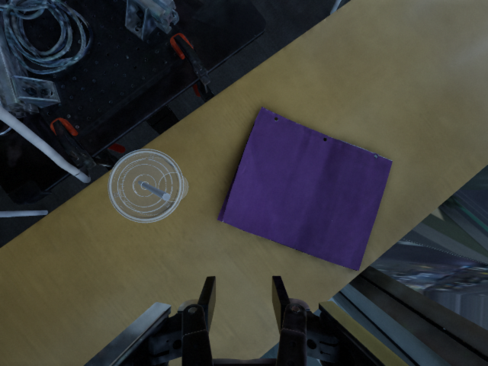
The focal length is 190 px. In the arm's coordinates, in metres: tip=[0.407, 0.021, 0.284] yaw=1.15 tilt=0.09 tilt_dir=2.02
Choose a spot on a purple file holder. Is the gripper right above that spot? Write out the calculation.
Purple file holder: pixel (296, 182)
Spot straight below the gripper: (237, 230)
Error right in the picture ≈ 0.116 m
Error up in the picture ≈ 0.095 m
Picture right, in the arm's axes = (cos(yaw), sin(yaw)) = (cos(1.15), sin(1.15)) = (0.408, 0.913)
Picture up, in the arm's axes = (-sin(yaw), cos(yaw)) = (-0.913, 0.408)
Move = error right × picture right + error up × picture up = 0.116 × (0.408, 0.913) + 0.095 × (-0.913, 0.408) = (-0.039, 0.145) m
Goal = tip + move = (0.407, 0.021) + (-0.039, 0.145) = (0.368, 0.166) m
Distance to move = √((-0.039)² + 0.145²) = 0.150 m
Lined up (within 0.02 m)? 0.150 ≥ 0.02, so no
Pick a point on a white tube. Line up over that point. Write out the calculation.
White tube: pixel (33, 139)
Spot straight below the gripper: (237, 230)
Error right in the picture ≈ -0.339 m
Error up in the picture ≈ 0.162 m
Picture right, in the arm's axes = (cos(yaw), sin(yaw)) = (cos(1.15), sin(1.15)) = (0.408, 0.913)
Picture up, in the arm's axes = (-sin(yaw), cos(yaw)) = (-0.913, 0.408)
Move = error right × picture right + error up × picture up = -0.339 × (0.408, 0.913) + 0.162 × (-0.913, 0.408) = (-0.286, -0.243) m
Goal = tip + move = (0.407, 0.021) + (-0.286, -0.243) = (0.121, -0.222) m
Distance to move = √((-0.286)² + (-0.243)²) = 0.375 m
Lined up before moving (within 0.02 m)? 0.375 ≥ 0.02, so no
